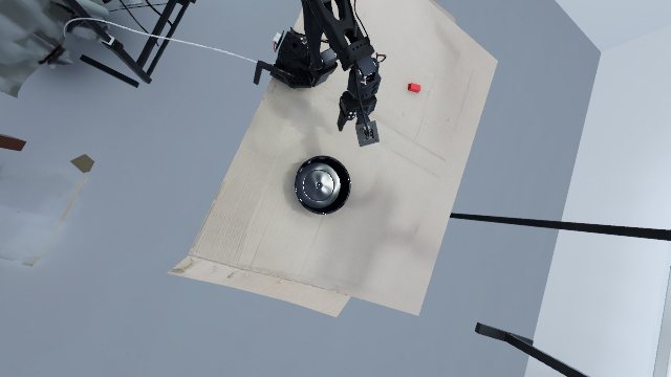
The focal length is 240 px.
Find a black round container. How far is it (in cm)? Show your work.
Position in the image: (332, 190)
Edges: (302, 164), (342, 205)
Apparent span = sqrt((342 - 302)^2 + (205 - 164)^2) = 57 px
Real span ≈ 14.2 cm
Depth = focal length * real span / apparent span = 240 * 14.2 / 57 = 59.8 cm
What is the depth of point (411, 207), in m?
0.73
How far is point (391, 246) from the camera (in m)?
0.70
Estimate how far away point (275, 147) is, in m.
0.59
